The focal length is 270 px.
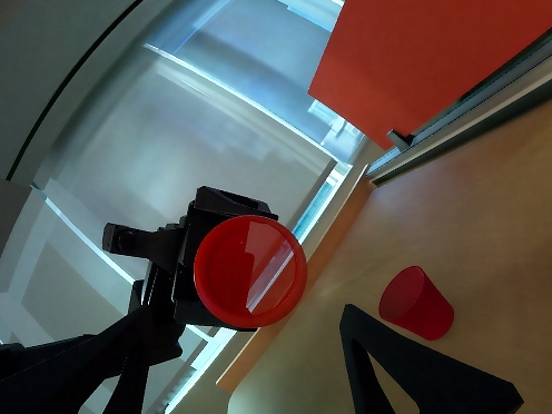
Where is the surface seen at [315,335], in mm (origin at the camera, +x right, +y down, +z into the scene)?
(101, 311, 614)

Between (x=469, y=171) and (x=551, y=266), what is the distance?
11.91 inches

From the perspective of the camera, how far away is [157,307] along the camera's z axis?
387mm

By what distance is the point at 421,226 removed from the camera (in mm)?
507

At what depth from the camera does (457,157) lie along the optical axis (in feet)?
1.671

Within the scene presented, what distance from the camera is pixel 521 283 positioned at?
208 millimetres

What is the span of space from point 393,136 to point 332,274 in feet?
1.467

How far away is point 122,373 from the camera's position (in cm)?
7.8

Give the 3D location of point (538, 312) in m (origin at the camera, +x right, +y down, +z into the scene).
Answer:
(0.259, 0.096, 0.167)

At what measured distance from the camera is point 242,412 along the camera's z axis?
0.607 metres

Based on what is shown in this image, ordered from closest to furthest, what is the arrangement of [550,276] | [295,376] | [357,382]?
[357,382], [550,276], [295,376]

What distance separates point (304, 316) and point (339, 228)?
0.339 m

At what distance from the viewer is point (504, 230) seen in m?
0.277

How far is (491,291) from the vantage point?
9.71 inches

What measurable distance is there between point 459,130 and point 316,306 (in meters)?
0.591

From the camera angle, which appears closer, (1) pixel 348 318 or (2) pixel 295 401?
(1) pixel 348 318

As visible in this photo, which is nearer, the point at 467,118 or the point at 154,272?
the point at 154,272
